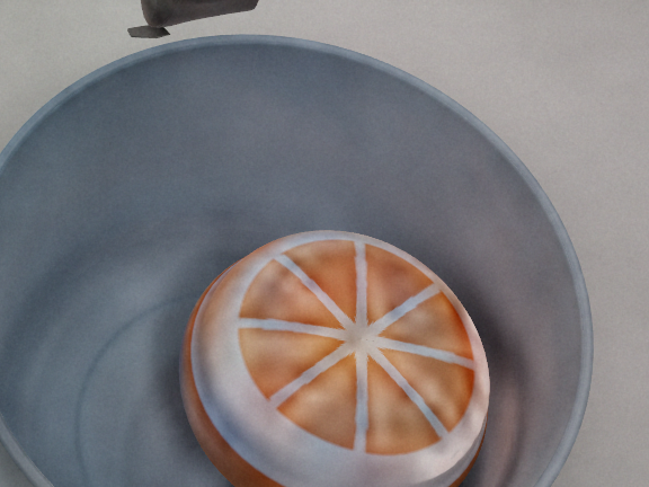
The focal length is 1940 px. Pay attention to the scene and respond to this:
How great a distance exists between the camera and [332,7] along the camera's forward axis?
1.448 feet

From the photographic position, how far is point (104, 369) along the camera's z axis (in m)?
0.373

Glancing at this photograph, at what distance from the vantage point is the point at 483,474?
37.0cm

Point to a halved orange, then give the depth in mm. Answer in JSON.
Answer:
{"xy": [285, 379], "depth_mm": 335}

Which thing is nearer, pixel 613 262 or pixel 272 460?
pixel 272 460

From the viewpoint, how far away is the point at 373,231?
389 millimetres

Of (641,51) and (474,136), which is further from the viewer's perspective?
(641,51)

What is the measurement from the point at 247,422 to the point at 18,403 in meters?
0.055

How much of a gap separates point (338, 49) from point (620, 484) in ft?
0.346

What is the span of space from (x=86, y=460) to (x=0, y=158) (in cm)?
6.5

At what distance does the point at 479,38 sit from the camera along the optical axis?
445mm

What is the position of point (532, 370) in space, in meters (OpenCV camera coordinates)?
(0.038, 0.023, 0.355)

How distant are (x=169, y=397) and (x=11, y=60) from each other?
3.52 inches

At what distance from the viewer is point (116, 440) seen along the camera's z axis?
1.198 ft

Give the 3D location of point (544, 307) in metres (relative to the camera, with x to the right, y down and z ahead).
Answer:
(0.040, 0.012, 0.351)

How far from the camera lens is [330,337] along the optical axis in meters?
0.341

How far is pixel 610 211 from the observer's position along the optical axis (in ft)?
1.394

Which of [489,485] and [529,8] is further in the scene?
[529,8]
